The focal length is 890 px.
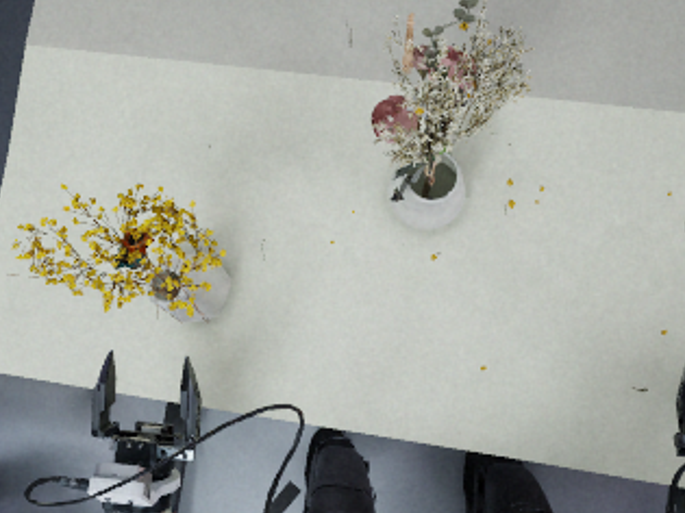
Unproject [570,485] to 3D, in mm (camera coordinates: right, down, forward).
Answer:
(419, 424, 1733)

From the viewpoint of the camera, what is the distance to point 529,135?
99.3 centimetres

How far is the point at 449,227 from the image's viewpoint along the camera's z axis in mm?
992

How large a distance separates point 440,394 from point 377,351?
0.081m

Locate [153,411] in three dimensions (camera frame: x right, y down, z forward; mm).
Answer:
(-381, 312, 1778)

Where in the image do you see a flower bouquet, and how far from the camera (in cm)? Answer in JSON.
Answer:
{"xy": [451, 83], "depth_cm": 68.2}

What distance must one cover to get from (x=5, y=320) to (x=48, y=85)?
282mm

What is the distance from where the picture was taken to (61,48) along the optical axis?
1025mm

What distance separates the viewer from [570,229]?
98.6 centimetres

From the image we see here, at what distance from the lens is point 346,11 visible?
39.77 inches

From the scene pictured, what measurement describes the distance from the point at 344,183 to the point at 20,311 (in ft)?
1.325

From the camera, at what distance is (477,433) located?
0.980 m

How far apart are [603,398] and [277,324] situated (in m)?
0.352

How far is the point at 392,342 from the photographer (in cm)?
98.9

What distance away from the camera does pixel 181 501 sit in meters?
1.766
